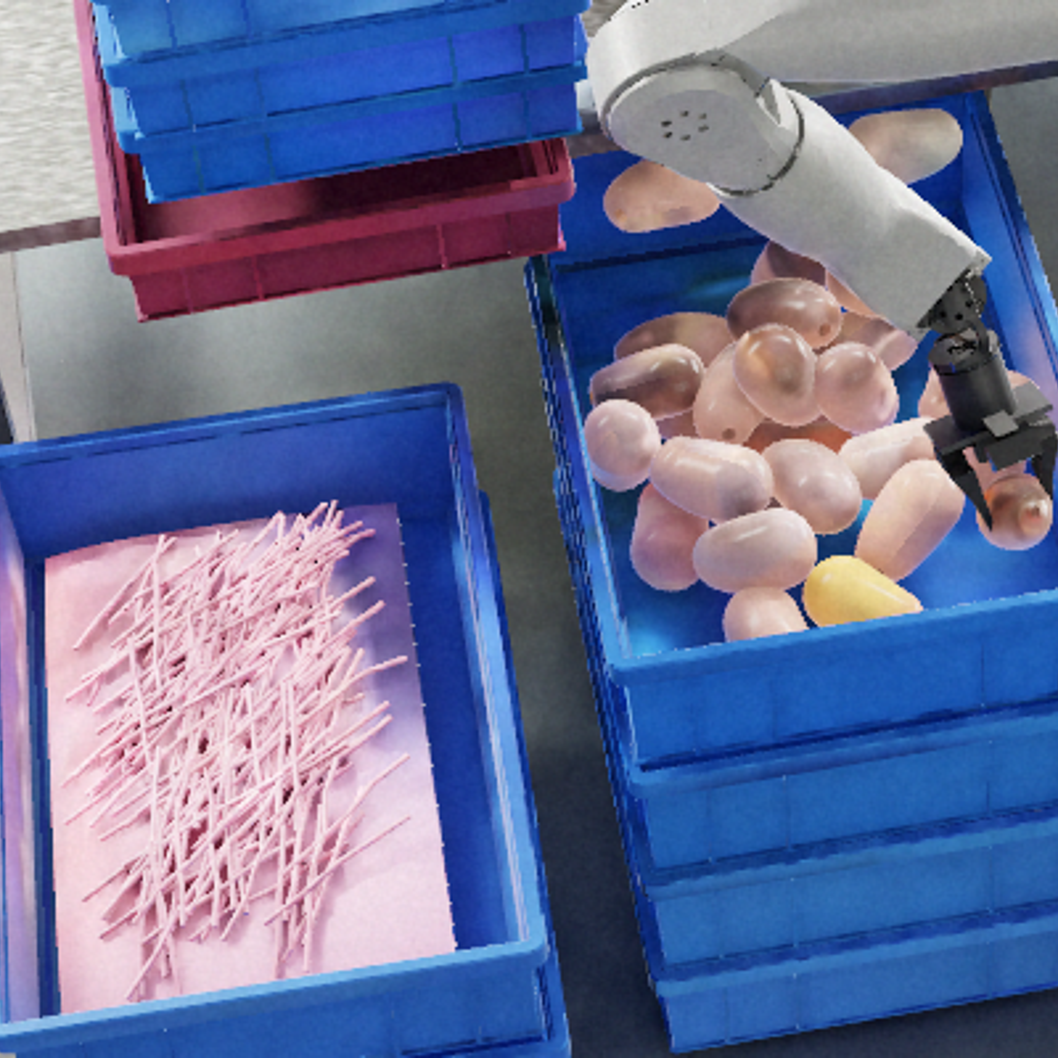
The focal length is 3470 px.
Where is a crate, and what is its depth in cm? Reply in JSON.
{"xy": [186, 80], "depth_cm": 275.5}
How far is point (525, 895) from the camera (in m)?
2.765
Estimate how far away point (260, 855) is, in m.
2.863
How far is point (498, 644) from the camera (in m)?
2.940
